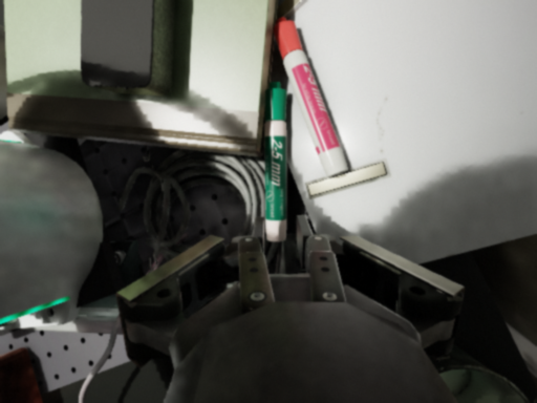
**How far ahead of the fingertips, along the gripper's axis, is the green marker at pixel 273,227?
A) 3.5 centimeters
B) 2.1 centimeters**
B)

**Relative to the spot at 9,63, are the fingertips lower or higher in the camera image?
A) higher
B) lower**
B)

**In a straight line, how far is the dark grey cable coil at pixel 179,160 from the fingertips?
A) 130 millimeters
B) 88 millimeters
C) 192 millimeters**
A)

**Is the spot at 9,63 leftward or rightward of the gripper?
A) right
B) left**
B)

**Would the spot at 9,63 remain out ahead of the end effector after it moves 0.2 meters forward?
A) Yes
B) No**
B)

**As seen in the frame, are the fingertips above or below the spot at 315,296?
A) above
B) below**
A)

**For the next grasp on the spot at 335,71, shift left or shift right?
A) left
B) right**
B)

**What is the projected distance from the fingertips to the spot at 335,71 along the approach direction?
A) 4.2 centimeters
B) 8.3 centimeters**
A)

